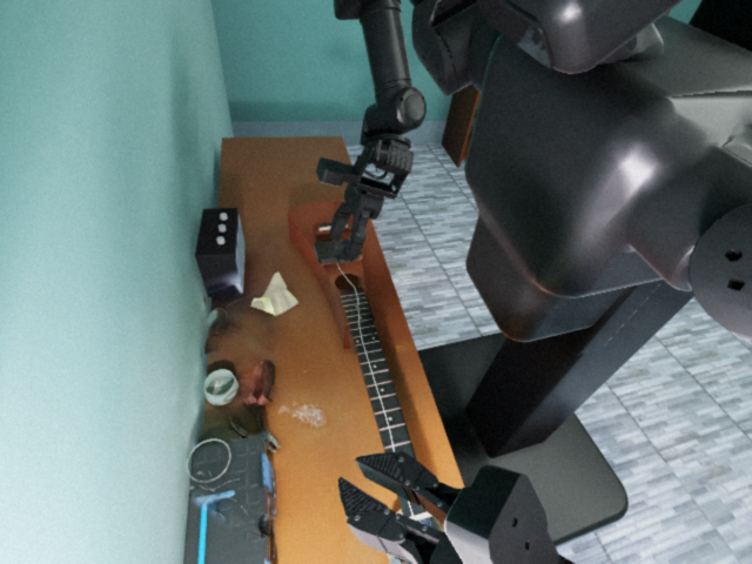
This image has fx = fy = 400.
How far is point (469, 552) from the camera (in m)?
0.206
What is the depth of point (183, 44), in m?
1.035
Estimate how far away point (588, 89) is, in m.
0.321
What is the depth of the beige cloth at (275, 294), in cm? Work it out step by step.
Actual span ≈ 8.9 cm
Opposite edges: (257, 307), (287, 287)
Span in pixels = √((287 − 257)² + (307 − 287)²) = 36 px
Distance from the camera = focal length × actual span / span in pixels = 400 × 8.9 / 36 = 98.9 cm
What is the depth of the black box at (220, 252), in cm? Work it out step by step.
Actual span ≈ 21.0 cm
Opposite edges: (220, 208), (220, 297)
Span in pixels = 297 − 208 = 89 px
Distance from the camera = focal length × actual span / span in pixels = 400 × 21.0 / 89 = 94.4 cm
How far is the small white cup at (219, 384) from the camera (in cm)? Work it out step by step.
Actual span ≈ 6.7 cm
Opposite edges: (215, 371), (226, 404)
Span in pixels = √((226 − 215)² + (404 − 371)²) = 35 px
Distance from the camera = focal length × actual span / span in pixels = 400 × 6.7 / 35 = 76.6 cm
